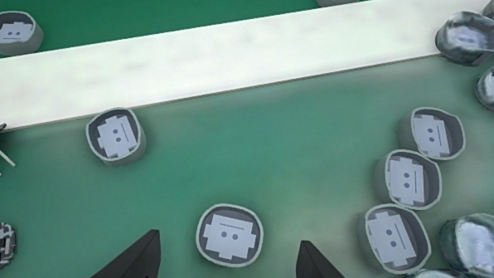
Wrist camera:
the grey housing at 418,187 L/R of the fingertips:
Right.
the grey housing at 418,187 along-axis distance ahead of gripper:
4 cm.
